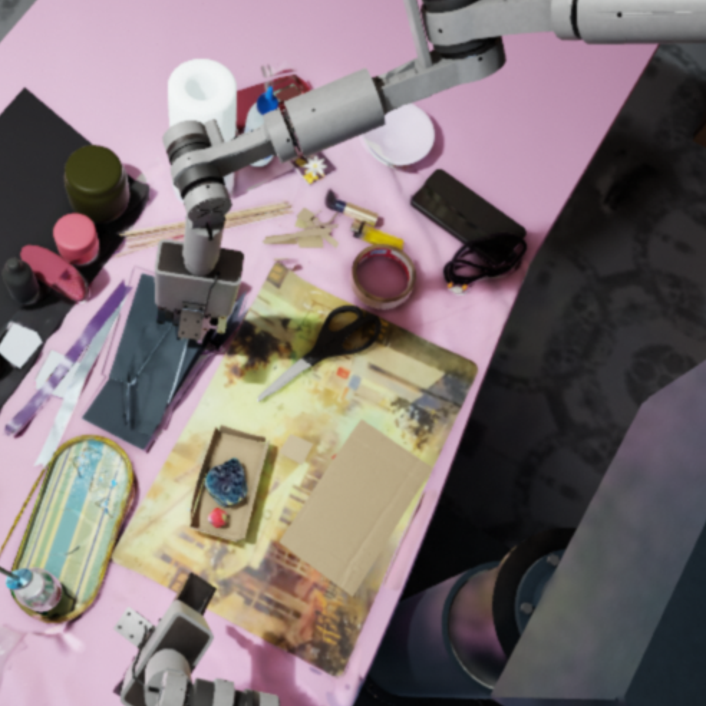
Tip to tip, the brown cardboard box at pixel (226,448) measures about 14.2 cm.
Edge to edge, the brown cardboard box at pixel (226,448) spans 7.9 cm.
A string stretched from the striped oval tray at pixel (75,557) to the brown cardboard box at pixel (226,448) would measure 24.0 cm.
